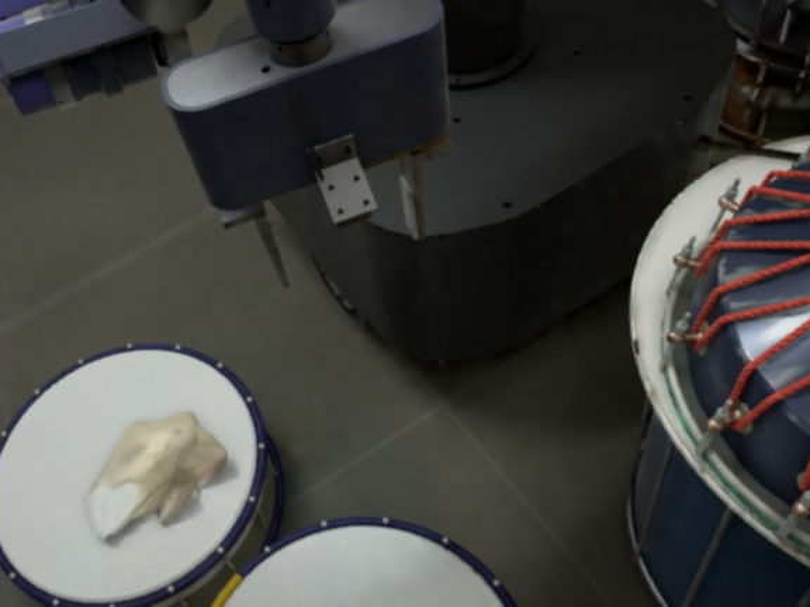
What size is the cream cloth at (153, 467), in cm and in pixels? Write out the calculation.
Real span: about 19.3 cm
Edge pixels: (92, 525), (199, 425)
Apparent span = sqrt((199 - 92)^2 + (525 - 425)^2) = 146 px
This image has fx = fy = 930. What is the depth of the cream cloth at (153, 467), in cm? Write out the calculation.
Depth = focal length * real span / apparent span = 930 * 19.3 / 146 = 122.9 cm
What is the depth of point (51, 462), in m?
1.320
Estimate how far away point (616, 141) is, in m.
1.144
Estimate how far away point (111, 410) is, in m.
1.353
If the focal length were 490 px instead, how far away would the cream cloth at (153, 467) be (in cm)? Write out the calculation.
Depth = focal length * real span / apparent span = 490 * 19.3 / 146 = 64.8 cm
